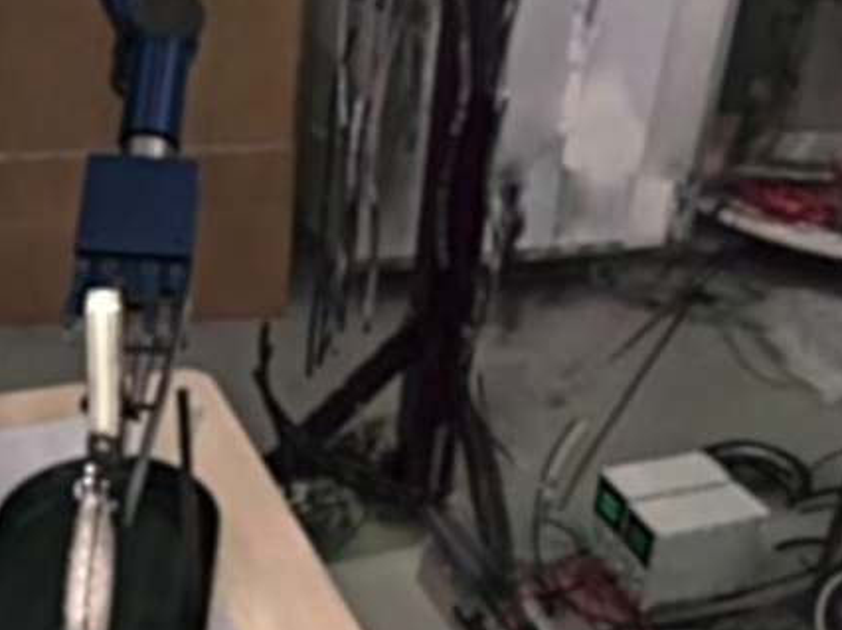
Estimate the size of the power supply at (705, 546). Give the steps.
Real size: about 22.2 cm
Endpoints: (615, 564), (762, 535)
Size in pixels = sqrt((762 - 615)^2 + (564 - 535)^2) = 150 px
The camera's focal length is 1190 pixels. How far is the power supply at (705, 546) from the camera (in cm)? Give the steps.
Depth = focal length * real size / size in pixels = 1190 * 22.2 / 150 = 176.1 cm
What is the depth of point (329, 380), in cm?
229.9
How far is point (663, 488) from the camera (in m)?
1.761
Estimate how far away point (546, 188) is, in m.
2.534
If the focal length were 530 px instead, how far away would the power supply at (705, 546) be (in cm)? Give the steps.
Depth = focal length * real size / size in pixels = 530 * 22.2 / 150 = 78.4 cm
